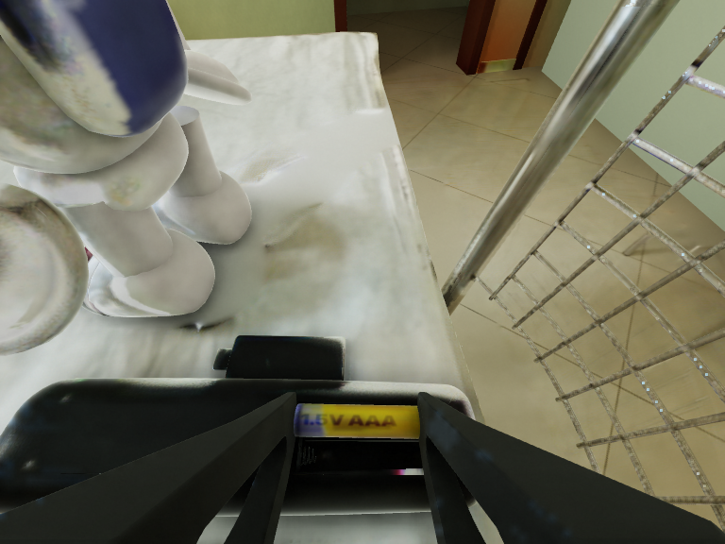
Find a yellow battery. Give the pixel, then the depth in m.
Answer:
[308,416], 0.103 m

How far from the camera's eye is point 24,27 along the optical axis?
69 mm

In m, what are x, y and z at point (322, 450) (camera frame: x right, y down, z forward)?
(-0.015, 0.066, 0.115)

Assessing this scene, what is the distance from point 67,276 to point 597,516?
0.128 m

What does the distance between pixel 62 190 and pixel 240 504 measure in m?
0.122

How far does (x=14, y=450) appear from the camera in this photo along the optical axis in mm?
107

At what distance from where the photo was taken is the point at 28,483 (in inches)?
4.01

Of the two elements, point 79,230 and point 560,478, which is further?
point 79,230

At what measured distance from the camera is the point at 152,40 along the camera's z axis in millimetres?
93

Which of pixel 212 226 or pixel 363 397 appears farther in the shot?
pixel 212 226

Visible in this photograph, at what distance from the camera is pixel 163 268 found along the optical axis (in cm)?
14.1

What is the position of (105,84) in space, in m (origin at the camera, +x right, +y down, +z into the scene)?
(-0.069, -0.050, 0.083)

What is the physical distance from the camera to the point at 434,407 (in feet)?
0.278

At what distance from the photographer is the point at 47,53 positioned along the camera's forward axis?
0.073m

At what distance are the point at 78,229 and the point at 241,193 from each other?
8.2 centimetres

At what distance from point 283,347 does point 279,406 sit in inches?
2.44

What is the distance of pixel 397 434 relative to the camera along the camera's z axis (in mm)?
102

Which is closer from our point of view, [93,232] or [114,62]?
[114,62]
